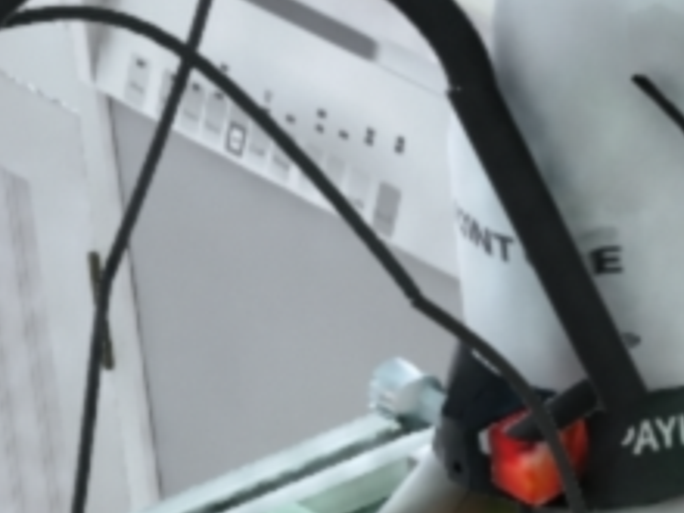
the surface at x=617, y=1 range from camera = 233cm.
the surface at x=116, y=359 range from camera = 360cm.
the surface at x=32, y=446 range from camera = 373cm.
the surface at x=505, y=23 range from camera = 237cm.
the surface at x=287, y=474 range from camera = 273cm.
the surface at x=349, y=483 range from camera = 271cm.
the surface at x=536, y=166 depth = 239cm.
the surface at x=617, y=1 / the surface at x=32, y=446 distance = 143cm.
